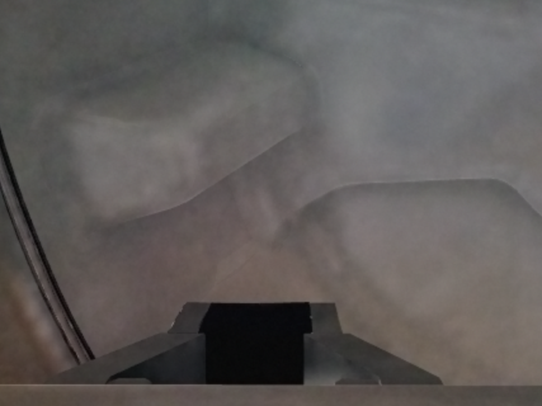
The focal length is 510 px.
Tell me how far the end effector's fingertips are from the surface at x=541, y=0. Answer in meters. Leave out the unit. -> 0.093
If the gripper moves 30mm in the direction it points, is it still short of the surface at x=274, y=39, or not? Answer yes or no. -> yes
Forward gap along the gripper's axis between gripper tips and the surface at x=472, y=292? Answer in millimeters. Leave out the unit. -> 58
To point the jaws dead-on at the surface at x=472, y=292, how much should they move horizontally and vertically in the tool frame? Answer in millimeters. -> 63 right, 11 down
